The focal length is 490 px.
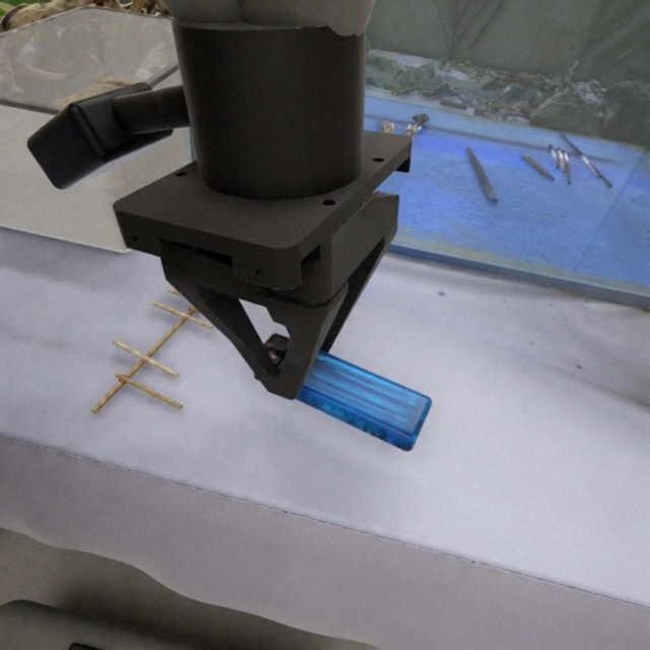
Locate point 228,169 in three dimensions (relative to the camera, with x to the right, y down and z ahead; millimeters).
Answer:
(-29, -47, 147)

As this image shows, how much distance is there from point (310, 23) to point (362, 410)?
145 mm

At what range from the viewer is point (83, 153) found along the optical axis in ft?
0.600

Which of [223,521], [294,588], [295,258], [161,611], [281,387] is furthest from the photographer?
[161,611]

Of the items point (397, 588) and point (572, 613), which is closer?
point (572, 613)

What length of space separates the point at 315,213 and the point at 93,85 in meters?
0.361

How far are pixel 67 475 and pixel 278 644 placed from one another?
2.382ft

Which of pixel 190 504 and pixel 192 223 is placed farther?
pixel 190 504

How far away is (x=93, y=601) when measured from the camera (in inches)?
32.66

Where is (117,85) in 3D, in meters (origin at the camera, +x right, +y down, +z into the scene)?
(-0.174, -0.200, 0.406)

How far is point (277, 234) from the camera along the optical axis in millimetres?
132

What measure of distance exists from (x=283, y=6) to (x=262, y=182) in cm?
4.5

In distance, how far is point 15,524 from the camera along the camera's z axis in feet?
1.081

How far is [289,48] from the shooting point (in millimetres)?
125

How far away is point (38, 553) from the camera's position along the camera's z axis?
34.46 inches

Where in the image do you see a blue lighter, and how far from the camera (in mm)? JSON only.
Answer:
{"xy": [370, 406], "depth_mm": 213}

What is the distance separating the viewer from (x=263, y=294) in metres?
0.160

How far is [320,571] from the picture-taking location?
0.250 metres
